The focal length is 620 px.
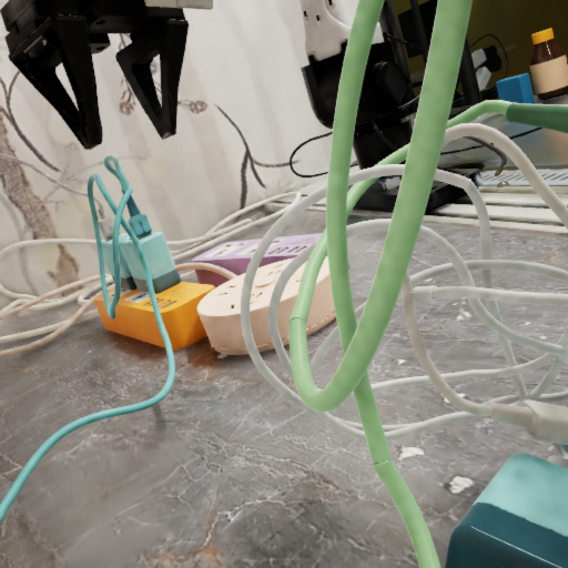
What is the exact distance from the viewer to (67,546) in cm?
26.1

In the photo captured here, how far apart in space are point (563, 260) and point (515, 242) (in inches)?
2.34

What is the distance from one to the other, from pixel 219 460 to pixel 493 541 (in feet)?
0.565

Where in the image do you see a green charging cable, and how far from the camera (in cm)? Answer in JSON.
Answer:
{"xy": [338, 205], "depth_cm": 11.0}

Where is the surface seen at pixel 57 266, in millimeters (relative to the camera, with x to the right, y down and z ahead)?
(-311, -24, 852)

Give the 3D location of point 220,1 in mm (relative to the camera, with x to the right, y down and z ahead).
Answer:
(-91, -404, 887)

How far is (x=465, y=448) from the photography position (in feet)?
0.777

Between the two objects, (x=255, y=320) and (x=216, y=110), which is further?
(x=216, y=110)

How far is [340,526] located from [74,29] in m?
0.326

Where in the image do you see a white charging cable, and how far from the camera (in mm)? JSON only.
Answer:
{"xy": [537, 181], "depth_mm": 154}

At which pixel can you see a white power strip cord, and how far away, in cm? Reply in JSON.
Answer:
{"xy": [223, 237], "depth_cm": 77.4}

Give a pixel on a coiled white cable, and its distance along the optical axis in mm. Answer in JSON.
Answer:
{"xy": [537, 395], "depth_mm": 198}

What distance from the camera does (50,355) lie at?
0.551 metres

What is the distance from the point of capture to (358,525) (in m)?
0.216

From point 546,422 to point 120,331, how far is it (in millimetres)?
425

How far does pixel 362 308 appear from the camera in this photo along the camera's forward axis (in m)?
0.177

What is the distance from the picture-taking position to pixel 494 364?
28.9 centimetres

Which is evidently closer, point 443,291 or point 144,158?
point 443,291

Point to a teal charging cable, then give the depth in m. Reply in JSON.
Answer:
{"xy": [39, 455], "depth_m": 0.262}

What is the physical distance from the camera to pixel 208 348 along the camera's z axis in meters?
0.435

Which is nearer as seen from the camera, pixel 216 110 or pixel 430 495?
pixel 430 495

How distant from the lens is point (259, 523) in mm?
235
